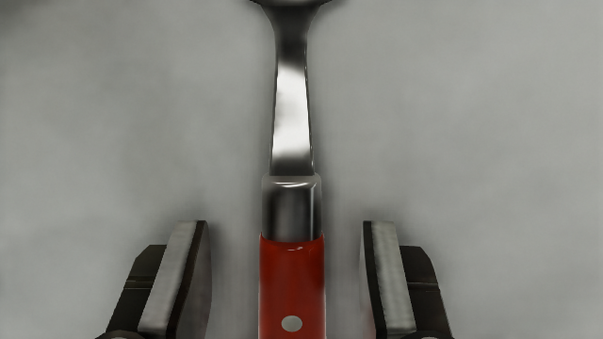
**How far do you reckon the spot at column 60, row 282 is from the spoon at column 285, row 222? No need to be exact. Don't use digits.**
Two inches.

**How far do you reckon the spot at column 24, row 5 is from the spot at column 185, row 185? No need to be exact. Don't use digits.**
Two inches.

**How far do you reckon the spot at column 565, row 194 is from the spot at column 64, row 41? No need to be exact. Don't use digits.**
Four inches.

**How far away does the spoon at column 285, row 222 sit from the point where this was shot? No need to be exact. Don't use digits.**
Six inches.

